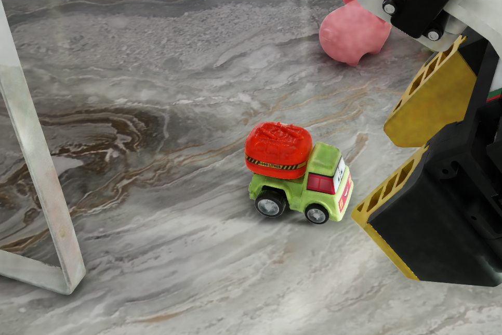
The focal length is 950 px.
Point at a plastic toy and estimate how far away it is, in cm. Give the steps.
Position in the image: (284, 162)
Edge pixels: (245, 165), (352, 181)
Size in the image = √((352 - 245)² + (181 - 165)²) = 108 px
Actual size ≈ 5.1 cm
Distance = focal length × actual size / size in the image = 950 × 5.1 / 108 = 44.9 cm
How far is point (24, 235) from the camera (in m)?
0.431
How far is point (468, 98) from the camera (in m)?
0.419
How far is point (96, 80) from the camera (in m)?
0.517
